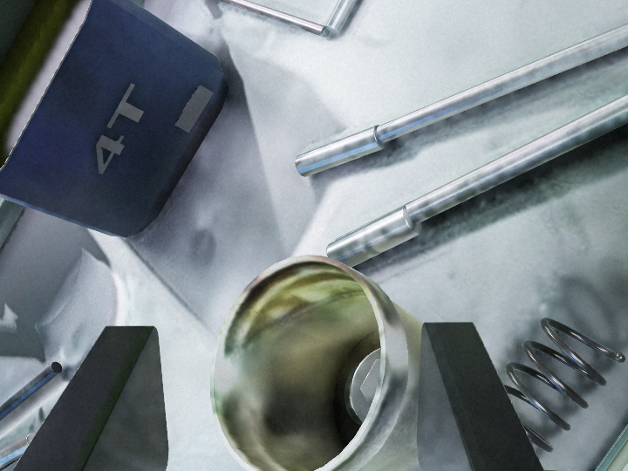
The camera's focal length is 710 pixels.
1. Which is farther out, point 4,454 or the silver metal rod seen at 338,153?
point 4,454
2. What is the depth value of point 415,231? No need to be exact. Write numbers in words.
thirty-six centimetres
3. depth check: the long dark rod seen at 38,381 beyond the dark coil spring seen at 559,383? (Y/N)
Y
